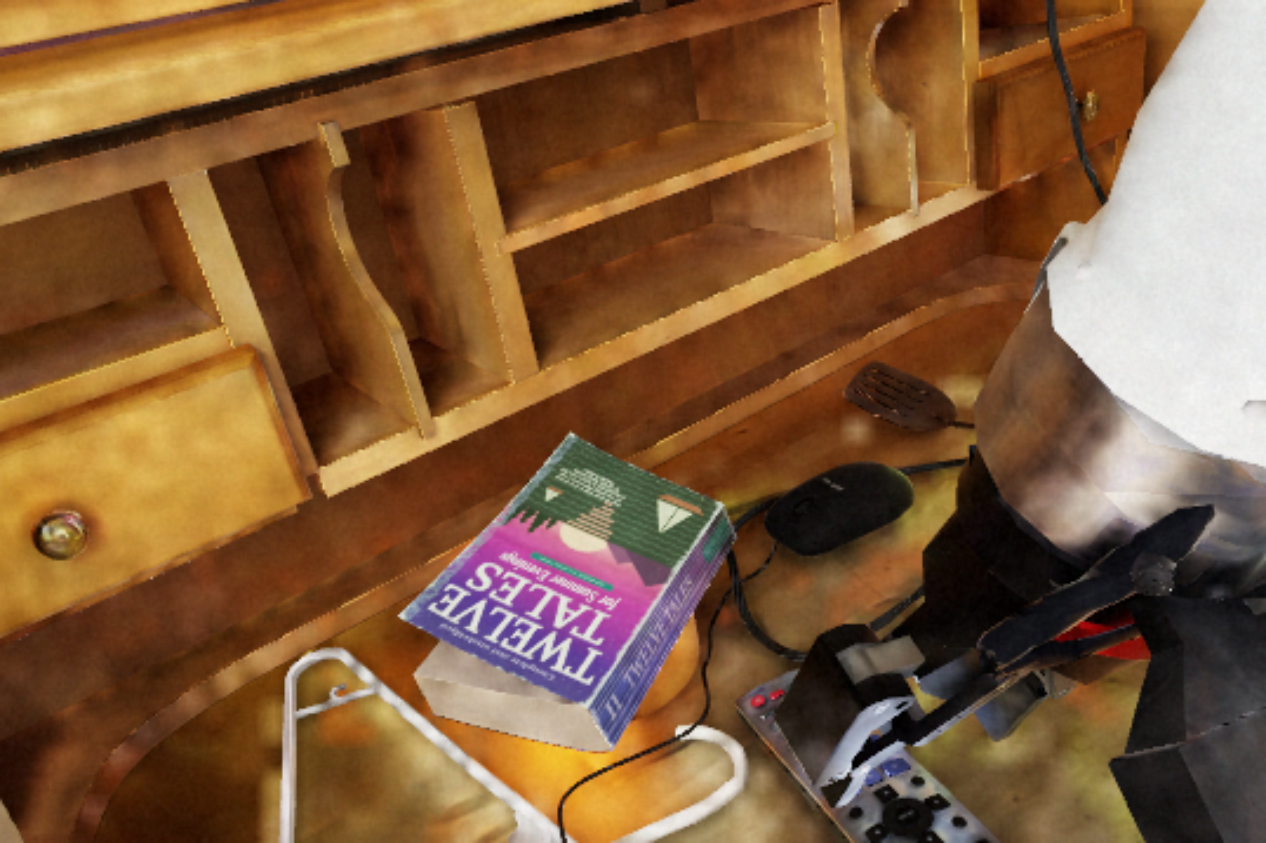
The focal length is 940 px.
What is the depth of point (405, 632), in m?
0.626
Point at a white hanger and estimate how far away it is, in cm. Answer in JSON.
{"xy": [537, 830], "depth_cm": 45.4}
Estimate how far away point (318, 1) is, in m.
0.399
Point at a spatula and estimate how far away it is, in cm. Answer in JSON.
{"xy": [925, 406], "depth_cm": 75.1}
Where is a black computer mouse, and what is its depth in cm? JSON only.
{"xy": [850, 512], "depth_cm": 61.5}
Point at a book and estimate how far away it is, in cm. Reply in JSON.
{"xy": [594, 603], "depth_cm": 47.3}
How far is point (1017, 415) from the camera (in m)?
0.235
